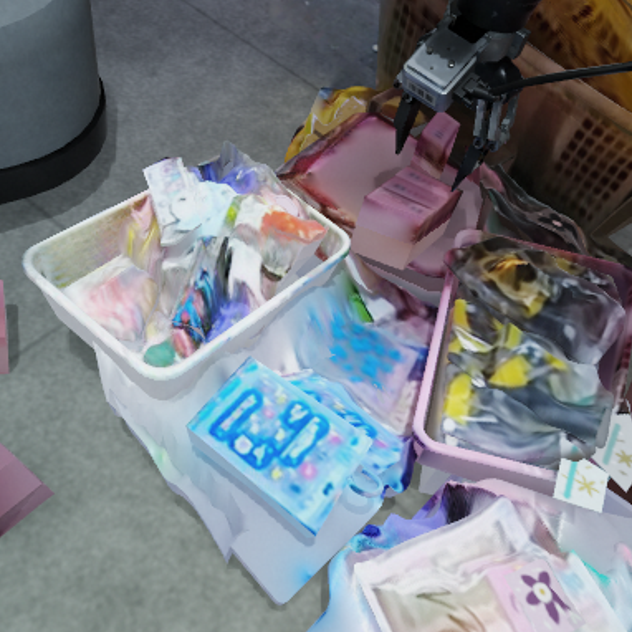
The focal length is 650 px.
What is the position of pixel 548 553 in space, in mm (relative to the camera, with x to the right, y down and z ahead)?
(199, 204, 537)

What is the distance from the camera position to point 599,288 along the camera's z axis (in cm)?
65.9

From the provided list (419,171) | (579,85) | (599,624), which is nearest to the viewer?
(599,624)

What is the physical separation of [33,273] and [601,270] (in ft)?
1.860

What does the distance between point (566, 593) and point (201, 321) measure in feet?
1.298

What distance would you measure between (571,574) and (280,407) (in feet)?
0.932

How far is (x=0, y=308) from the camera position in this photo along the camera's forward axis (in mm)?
671

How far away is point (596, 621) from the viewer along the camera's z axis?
0.512 meters

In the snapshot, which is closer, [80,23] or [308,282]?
[308,282]

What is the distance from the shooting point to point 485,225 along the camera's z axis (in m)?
0.775

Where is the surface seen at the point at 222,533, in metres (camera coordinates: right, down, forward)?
(-0.079, 0.185, 0.528)

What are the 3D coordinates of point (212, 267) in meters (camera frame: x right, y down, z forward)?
(-0.093, -0.042, 0.586)

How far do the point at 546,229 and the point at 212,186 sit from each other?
38.7 centimetres

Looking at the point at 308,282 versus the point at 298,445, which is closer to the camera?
the point at 298,445

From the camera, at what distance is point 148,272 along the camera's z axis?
2.078 ft

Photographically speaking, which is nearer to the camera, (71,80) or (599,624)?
(599,624)

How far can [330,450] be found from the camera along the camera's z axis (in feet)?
1.698

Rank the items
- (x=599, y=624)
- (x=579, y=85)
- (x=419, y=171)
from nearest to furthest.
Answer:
(x=599, y=624) < (x=419, y=171) < (x=579, y=85)

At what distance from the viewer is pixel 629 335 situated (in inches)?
25.24

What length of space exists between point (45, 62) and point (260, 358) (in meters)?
0.380

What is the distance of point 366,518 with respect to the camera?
1.832 ft

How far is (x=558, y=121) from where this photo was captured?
80.2 cm

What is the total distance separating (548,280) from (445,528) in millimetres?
262
